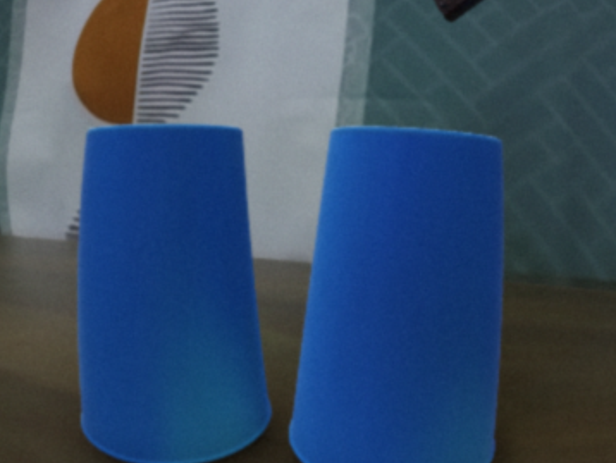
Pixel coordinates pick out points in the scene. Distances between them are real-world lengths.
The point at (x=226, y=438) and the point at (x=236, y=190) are 64mm apart.
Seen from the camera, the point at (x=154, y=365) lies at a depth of 110mm.
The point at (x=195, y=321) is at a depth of 113mm.
